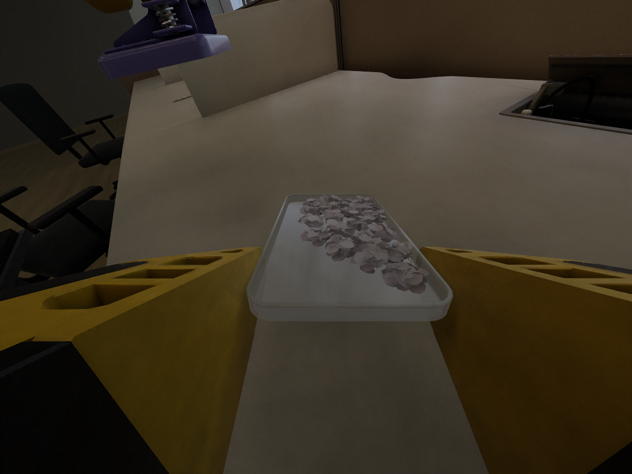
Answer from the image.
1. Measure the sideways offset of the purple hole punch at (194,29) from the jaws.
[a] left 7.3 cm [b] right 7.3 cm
a
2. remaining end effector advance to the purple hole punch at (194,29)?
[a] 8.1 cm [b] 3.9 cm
a
